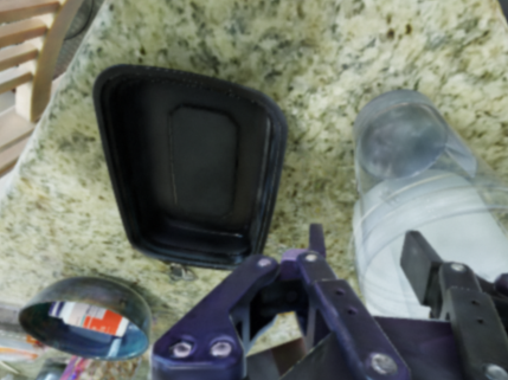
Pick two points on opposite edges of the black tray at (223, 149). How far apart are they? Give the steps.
True span ≈ 15.2 cm
Edges: (104, 154), (279, 184)
Span in pixels = sqrt((279 - 104)^2 + (184 - 154)^2) = 178 px
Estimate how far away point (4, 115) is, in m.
0.540
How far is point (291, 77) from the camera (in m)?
0.255
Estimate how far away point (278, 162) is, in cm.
26.1
